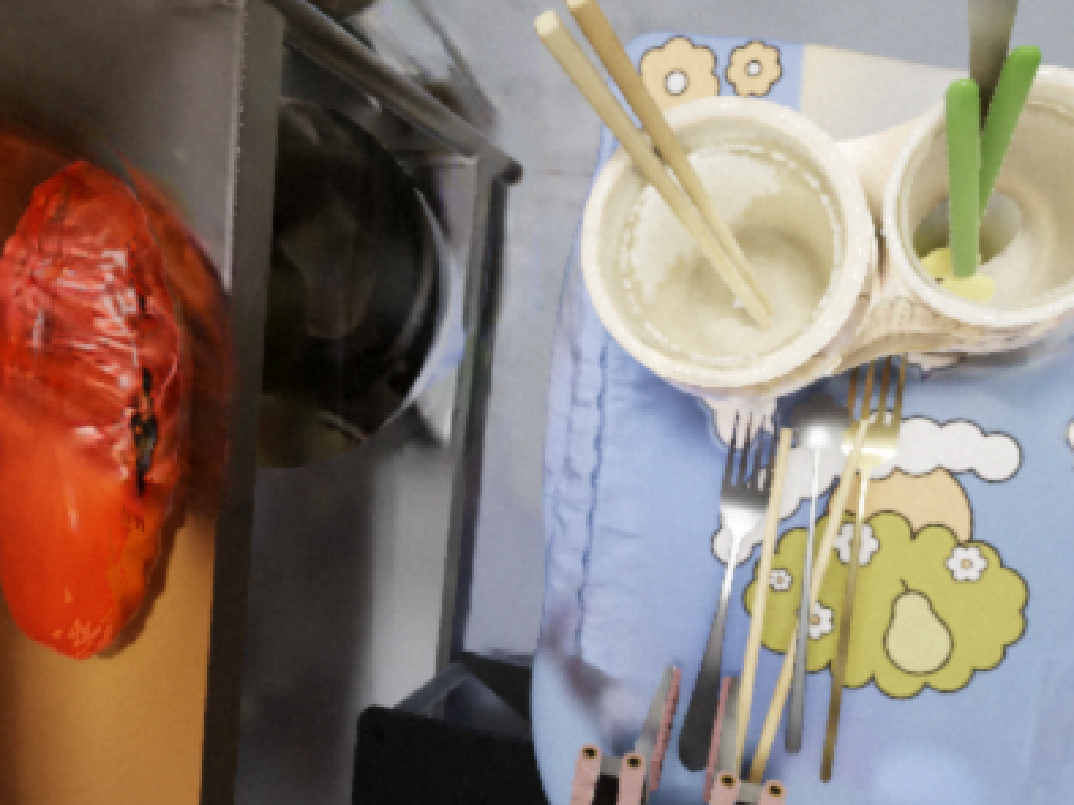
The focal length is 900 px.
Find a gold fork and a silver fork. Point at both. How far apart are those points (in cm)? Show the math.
Gold fork: pixel (876, 451), depth ~ 42.2 cm
Silver fork: pixel (740, 522), depth ~ 44.1 cm
Difference across the image ~ 7.0 cm
Depth difference = 44.1 - 42.2 = 1.9 cm
Total distance = sqrt(difference across the image**2 + depth difference**2) = sqrt(7.0**2 + 1.9**2) = 7.3 cm
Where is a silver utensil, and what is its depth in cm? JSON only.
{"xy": [821, 432], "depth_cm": 42.8}
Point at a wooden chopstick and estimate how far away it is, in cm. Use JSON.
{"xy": [565, 58], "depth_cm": 22.6}
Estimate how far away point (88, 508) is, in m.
0.524
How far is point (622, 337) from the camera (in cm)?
28.4
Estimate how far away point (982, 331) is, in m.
0.313
